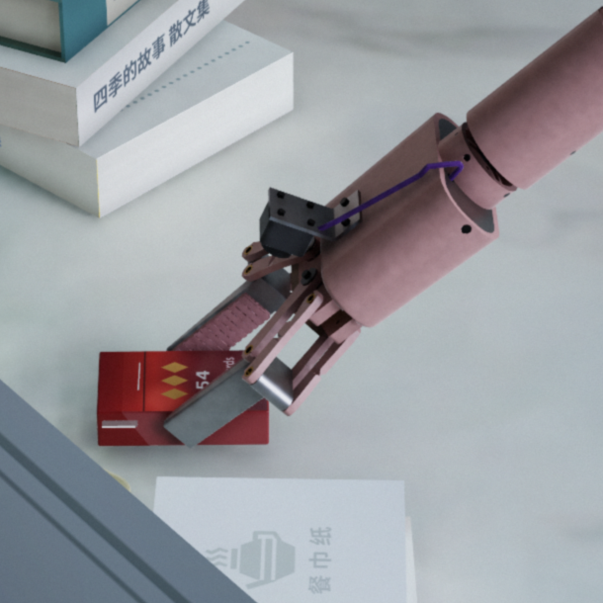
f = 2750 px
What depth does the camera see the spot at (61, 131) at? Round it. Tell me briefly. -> About 1.6 m.
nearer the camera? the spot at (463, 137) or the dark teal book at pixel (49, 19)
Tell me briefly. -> The spot at (463, 137).
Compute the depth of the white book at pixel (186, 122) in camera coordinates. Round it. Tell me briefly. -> Estimated at 1.6 m.
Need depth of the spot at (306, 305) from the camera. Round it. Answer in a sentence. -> I'd say 1.4 m.
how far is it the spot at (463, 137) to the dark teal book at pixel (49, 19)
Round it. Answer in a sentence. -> It's about 0.4 m.
